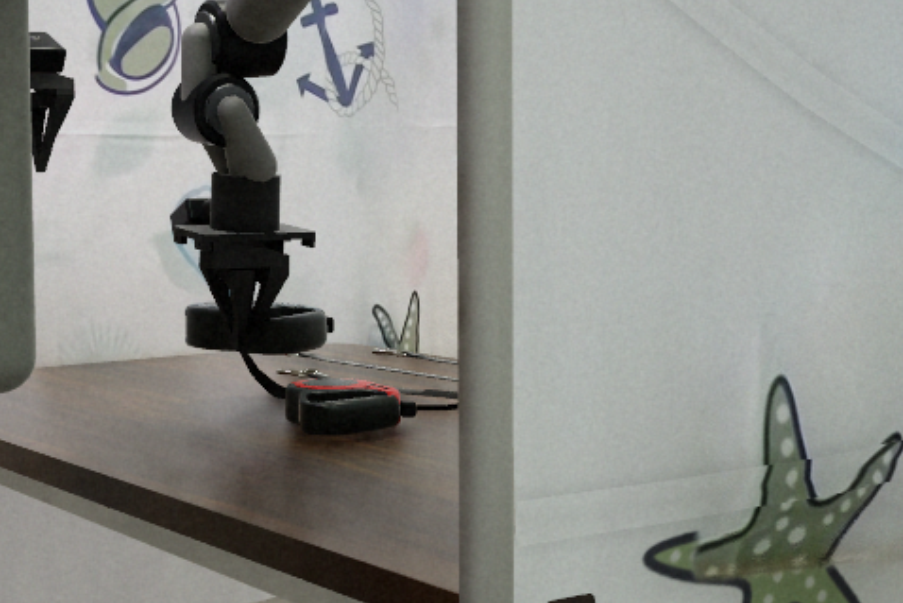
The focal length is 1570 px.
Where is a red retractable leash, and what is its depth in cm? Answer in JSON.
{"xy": [361, 413], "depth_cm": 119.3}
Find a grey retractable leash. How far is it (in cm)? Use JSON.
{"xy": [299, 320], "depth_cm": 128.7}
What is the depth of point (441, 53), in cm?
177.6
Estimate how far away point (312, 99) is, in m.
1.856
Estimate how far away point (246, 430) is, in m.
1.247
